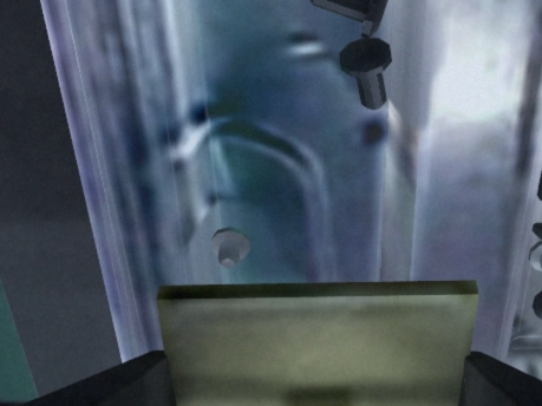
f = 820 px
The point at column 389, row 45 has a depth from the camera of eleven centimetres.
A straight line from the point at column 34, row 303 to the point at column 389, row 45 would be nine centimetres long.
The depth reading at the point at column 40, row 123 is thirteen centimetres.
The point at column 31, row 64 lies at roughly thirteen centimetres from the camera.
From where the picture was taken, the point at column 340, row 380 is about eleven centimetres away.
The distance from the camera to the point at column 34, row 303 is sixteen centimetres.
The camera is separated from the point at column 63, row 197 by fourteen centimetres.
